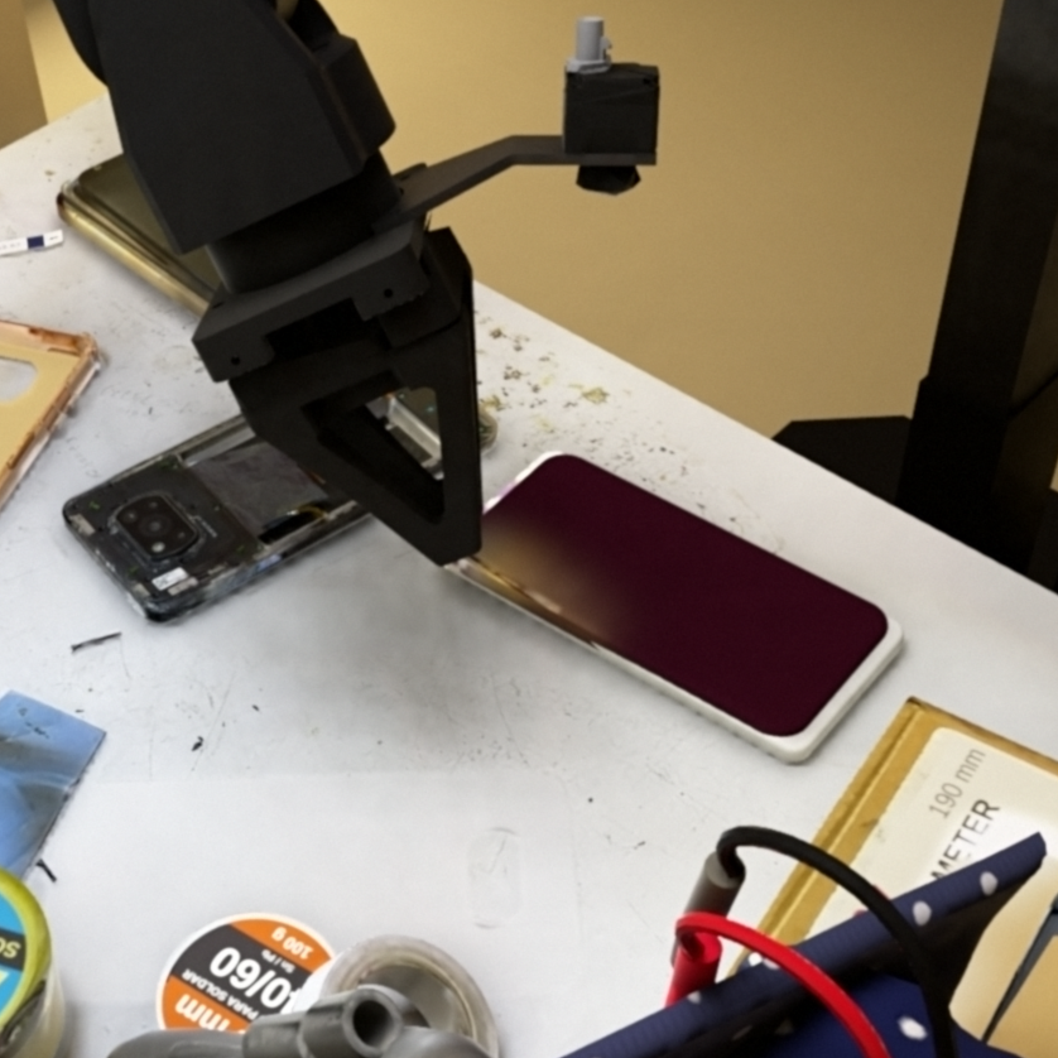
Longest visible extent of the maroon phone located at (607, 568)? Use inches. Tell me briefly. Estimated 6.0 inches.
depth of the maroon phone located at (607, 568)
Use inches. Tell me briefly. It's about 25.9 inches away.
